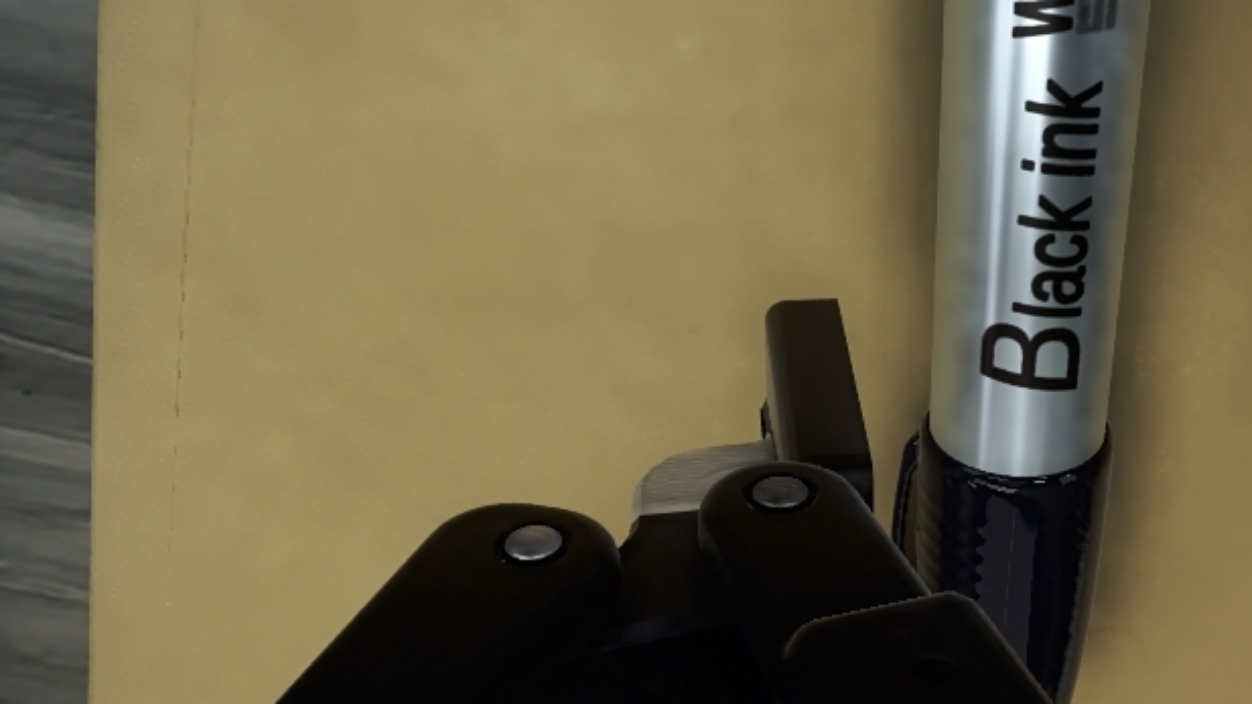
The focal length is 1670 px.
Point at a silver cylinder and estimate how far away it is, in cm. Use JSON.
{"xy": [1039, 408], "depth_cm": 18.7}
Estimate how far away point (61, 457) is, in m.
1.392
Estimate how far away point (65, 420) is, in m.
1.371
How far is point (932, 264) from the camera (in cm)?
20.3
